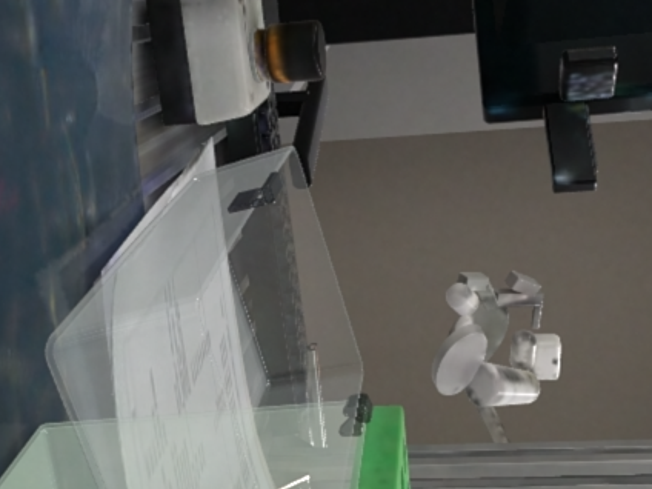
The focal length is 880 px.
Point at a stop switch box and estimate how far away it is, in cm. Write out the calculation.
Position in the image: (211, 85)
Opposite edges: (153, 60), (324, 35)
Size in pixels = √((324 - 153)² + (60 - 35)²) = 173 px
Real size ≈ 9.6 cm
Depth = focal length × real size / size in pixels = 880 × 9.6 / 173 = 48.8 cm
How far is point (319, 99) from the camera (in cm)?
143.6
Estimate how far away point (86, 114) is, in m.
0.389
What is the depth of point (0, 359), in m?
0.308
